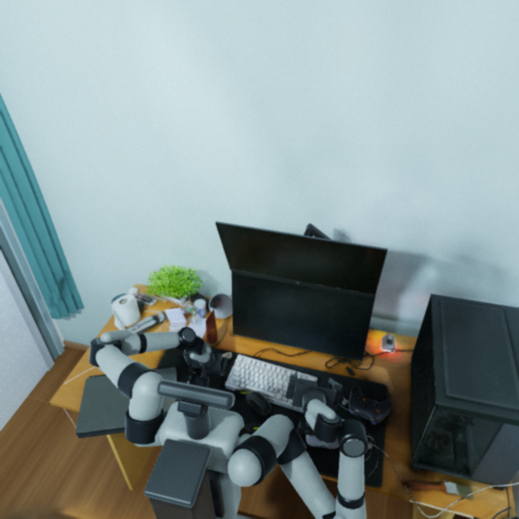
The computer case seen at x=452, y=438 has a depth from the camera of 4 feet.
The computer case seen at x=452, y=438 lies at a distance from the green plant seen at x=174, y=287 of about 4 feet.
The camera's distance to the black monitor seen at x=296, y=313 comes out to 6 feet.
